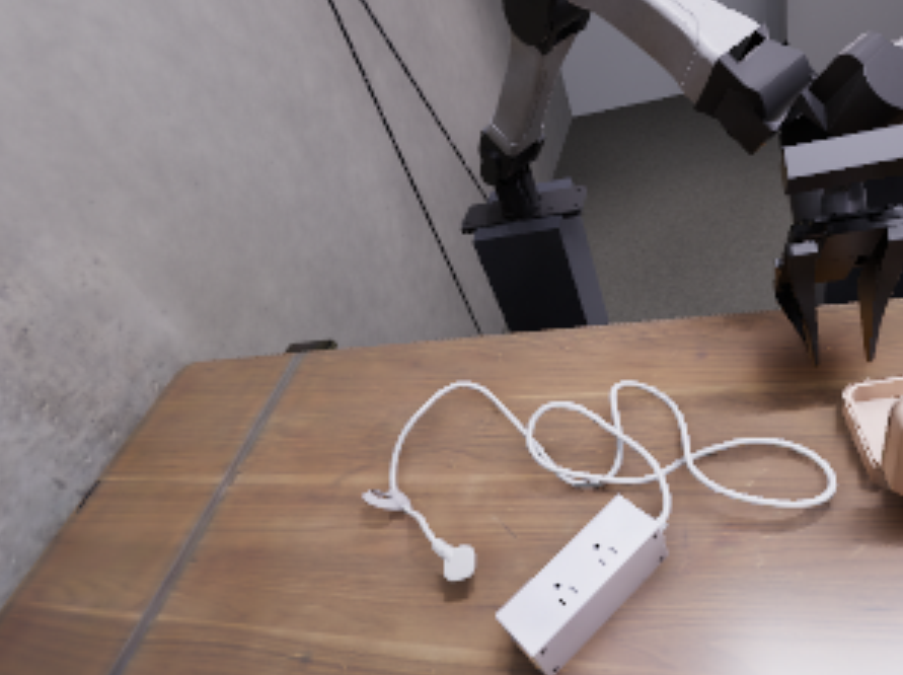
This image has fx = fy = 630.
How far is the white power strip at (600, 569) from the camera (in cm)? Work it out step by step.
Real span ≈ 14.0 cm
Edges: (519, 650), (650, 520)
Span in pixels = √((650 − 519)² + (650 − 520)²) = 185 px
Distance = focal length × real span / span in pixels = 630 × 14.0 / 185 = 47.7 cm
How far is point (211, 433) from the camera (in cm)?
84.3
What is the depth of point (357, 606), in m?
0.59
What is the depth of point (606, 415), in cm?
65.3
